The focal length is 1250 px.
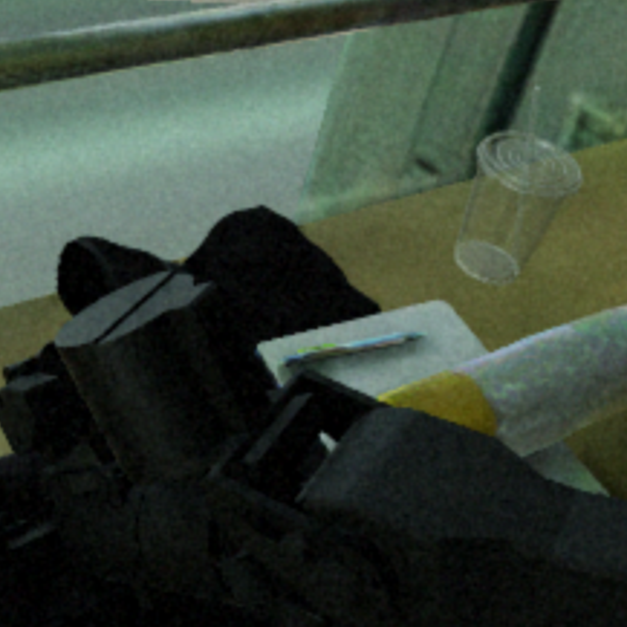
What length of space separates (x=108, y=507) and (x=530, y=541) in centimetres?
18.4

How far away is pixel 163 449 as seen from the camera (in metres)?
0.45

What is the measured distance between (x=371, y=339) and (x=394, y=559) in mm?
522

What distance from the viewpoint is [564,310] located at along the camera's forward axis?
1.15 m

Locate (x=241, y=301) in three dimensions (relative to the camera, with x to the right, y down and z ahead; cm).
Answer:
(-5.3, -0.8, 90.5)

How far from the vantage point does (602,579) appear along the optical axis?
0.40 metres

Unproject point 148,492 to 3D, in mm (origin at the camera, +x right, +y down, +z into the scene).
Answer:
(-66, 71, 493)

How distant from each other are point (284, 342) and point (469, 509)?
1.629 ft

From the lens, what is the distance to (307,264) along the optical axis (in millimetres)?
964

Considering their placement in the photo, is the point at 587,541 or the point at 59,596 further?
the point at 59,596

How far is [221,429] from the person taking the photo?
17.75 inches

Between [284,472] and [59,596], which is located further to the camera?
[59,596]

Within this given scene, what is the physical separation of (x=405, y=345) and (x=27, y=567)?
0.47 m

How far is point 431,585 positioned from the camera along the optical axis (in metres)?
0.41

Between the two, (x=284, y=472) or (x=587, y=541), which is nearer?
(x=587, y=541)

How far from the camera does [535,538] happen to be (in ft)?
1.34

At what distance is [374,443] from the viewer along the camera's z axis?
0.44m
